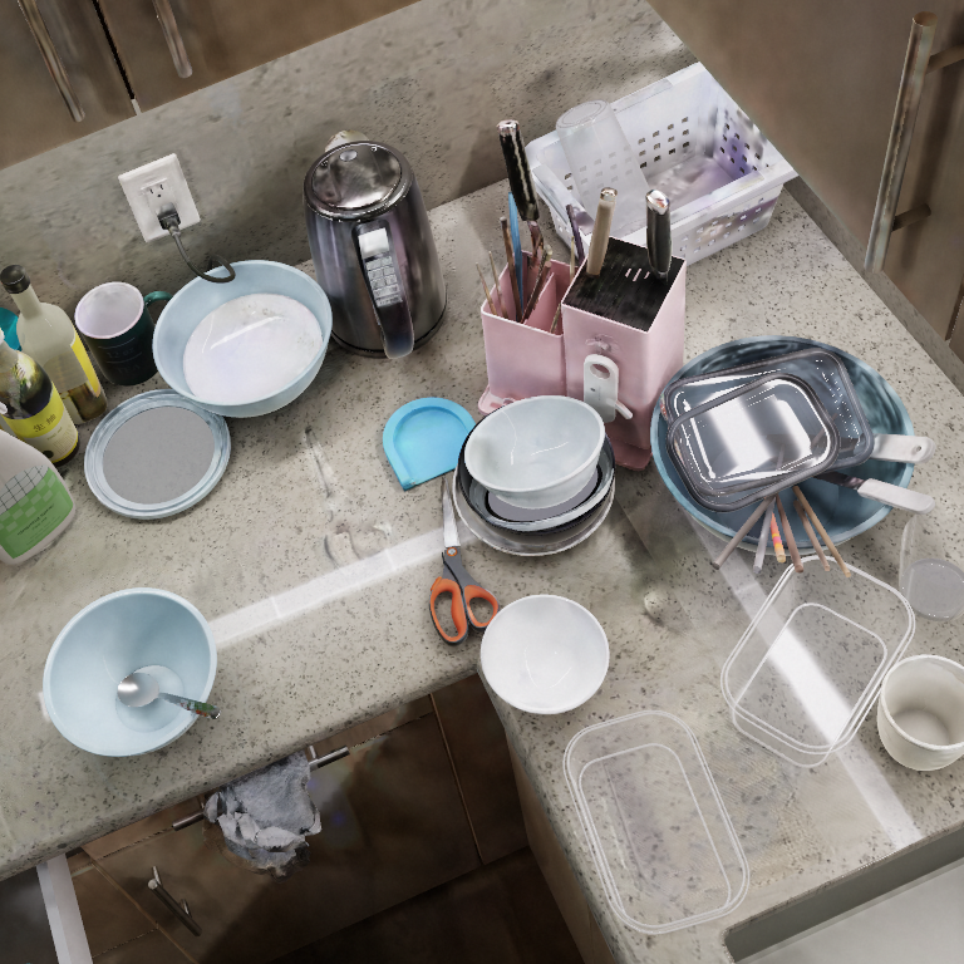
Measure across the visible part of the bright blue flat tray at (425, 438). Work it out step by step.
Real span ≈ 11.1 cm
Edge pixels: (386, 458), (470, 416)
Span in pixels = √((470 - 386)² + (458 - 416)²) = 94 px
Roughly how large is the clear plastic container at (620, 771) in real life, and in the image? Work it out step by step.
Real span ≈ 19.9 cm
Edge pixels: (619, 716), (692, 924)
Span in pixels = √((692 - 619)² + (924 - 716)²) = 220 px
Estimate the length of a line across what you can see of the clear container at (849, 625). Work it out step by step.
Real span ≈ 19.8 cm
Edge pixels: (762, 745), (865, 572)
Span in pixels = √((865 - 762)² + (745 - 572)²) = 201 px
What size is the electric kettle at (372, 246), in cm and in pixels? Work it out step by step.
Real span ≈ 27.2 cm
Edge pixels: (345, 130), (398, 357)
Span in pixels = √((398 - 345)² + (357 - 130)²) = 233 px
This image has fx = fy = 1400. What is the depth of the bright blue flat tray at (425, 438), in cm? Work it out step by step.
Distance = focal length × real span / span in pixels = 1400 × 11.1 / 94 = 165.3 cm
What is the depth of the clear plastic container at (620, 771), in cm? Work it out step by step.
Distance = focal length × real span / span in pixels = 1400 × 19.9 / 220 = 126.6 cm
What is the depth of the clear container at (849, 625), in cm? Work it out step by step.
Distance = focal length × real span / span in pixels = 1400 × 19.8 / 201 = 137.9 cm
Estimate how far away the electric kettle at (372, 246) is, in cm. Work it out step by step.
Distance = focal length × real span / span in pixels = 1400 × 27.2 / 233 = 163.4 cm
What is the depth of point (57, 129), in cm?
116.8
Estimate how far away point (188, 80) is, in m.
1.180
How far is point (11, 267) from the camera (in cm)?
155.9
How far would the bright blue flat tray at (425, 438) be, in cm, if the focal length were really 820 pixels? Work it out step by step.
Distance = focal length × real span / span in pixels = 820 × 11.1 / 94 = 96.8 cm
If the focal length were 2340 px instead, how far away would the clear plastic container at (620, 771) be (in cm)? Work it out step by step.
Distance = focal length × real span / span in pixels = 2340 × 19.9 / 220 = 211.7 cm
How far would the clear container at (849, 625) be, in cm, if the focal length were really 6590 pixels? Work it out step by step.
Distance = focal length × real span / span in pixels = 6590 × 19.8 / 201 = 649.2 cm
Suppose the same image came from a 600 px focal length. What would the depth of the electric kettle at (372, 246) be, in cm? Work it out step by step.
Distance = focal length × real span / span in pixels = 600 × 27.2 / 233 = 70.0 cm
